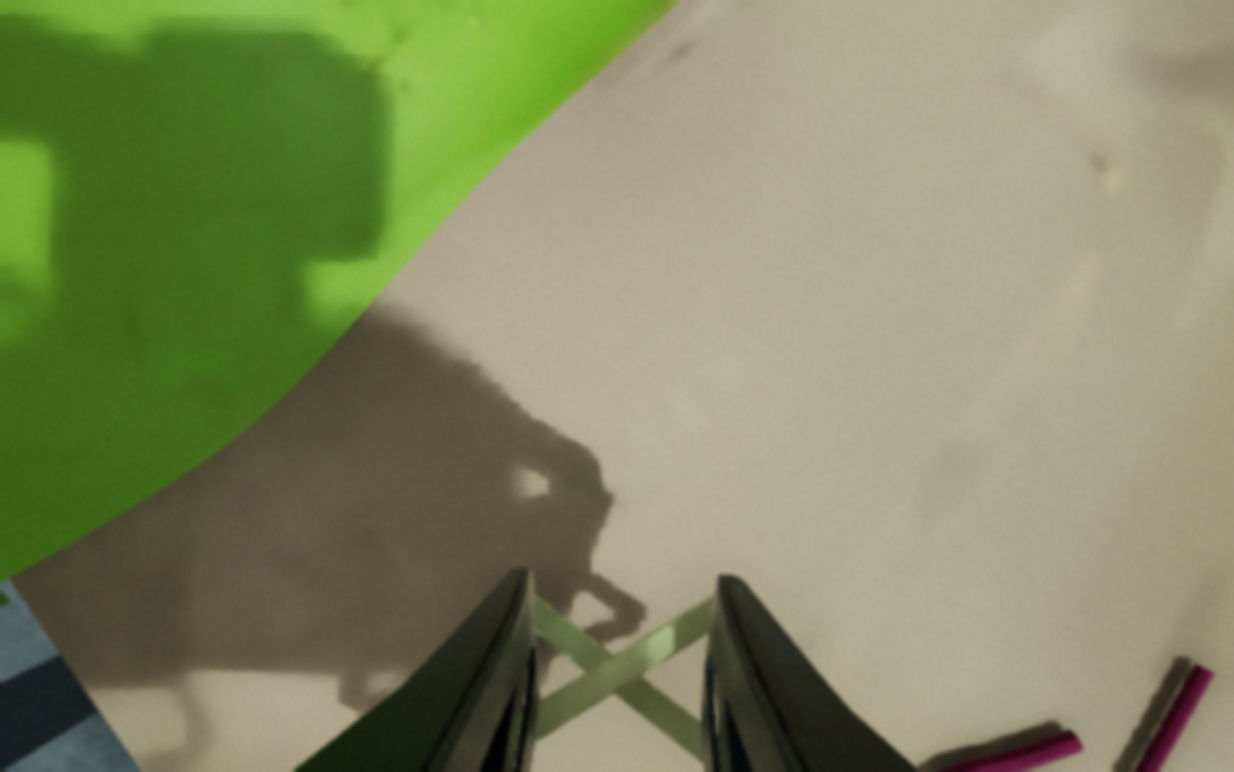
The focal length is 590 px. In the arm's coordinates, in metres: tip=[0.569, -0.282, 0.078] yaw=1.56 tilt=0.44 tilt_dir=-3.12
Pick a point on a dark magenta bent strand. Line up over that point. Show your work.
Dark magenta bent strand: pixel (1182, 710)
Where the gripper would land: (623, 537)
Gap right in the image ≈ 0.125 m
Gap up in the image ≈ -0.034 m
Image right, in the arm's axes = (cos(yaw), sin(yaw)) = (cos(1.56), sin(1.56)) = (0.011, 1.000)
Image up, in the arm's axes = (-sin(yaw), cos(yaw)) = (-1.000, 0.011)
Move = gap right × image right + gap up × image up = 0.125 × (0.011, 1.000) + (-0.034) × (-1.000, 0.011) = (0.035, 0.125) m
Goal = tip + move = (0.569, -0.282) + (0.035, 0.125) = (0.604, -0.157) m
Distance to move = √(0.035² + 0.125²) = 0.130 m
Lined up to begin with (within 0.02 m)? 0.130 ≥ 0.02, so no
